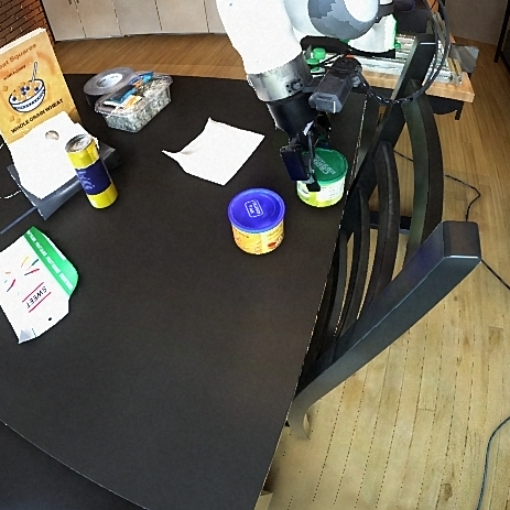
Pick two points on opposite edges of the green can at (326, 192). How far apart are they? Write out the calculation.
Actual size ≈ 7.8 cm
Edge pixels: (298, 195), (343, 191)
Size in pixels = √((343 − 298)² + (195 − 191)²) = 45 px
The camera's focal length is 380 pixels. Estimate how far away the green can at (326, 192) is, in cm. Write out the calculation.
Distance = focal length × actual size ÷ size in pixels = 380 × 7.8 ÷ 45 = 65.9 cm
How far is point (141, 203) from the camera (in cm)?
71.0
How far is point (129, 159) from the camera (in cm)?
80.5
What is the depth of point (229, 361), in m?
0.49
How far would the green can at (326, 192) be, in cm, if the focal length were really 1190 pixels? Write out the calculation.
Distance = focal length × actual size ÷ size in pixels = 1190 × 7.8 ÷ 45 = 206.3 cm
